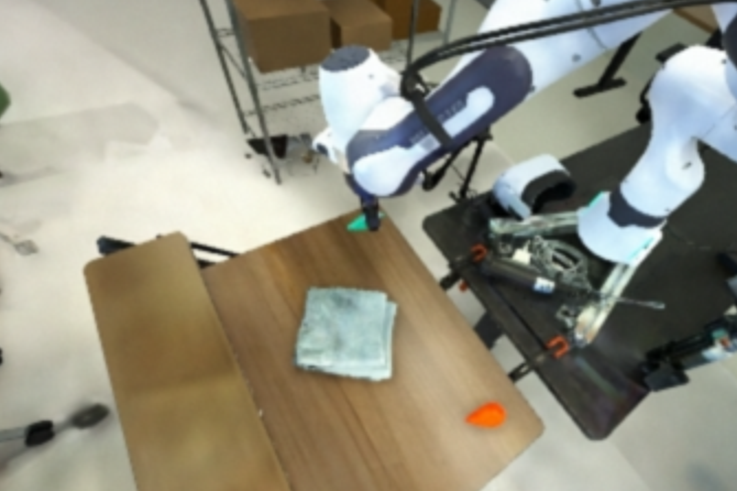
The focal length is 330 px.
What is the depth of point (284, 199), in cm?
171.5
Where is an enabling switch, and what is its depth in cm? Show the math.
Position in the image: (493, 265)
Edges: (484, 261), (600, 296)
Size in the image = √((600 − 484)² + (296 − 261)²) = 121 px
Real size ≈ 25.4 cm
Depth = focal length × real size / size in the image = 330 × 25.4 / 121 = 69.3 cm
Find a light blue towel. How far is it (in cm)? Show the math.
Position in the image: (335, 318)
Edges: (301, 325), (391, 338)
Size in the image = √((391 − 301)² + (338 − 325)²) = 91 px
Real size ≈ 17.4 cm
Depth = focal length × real size / size in the image = 330 × 17.4 / 91 = 63.1 cm
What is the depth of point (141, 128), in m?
1.825
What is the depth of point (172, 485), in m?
0.406
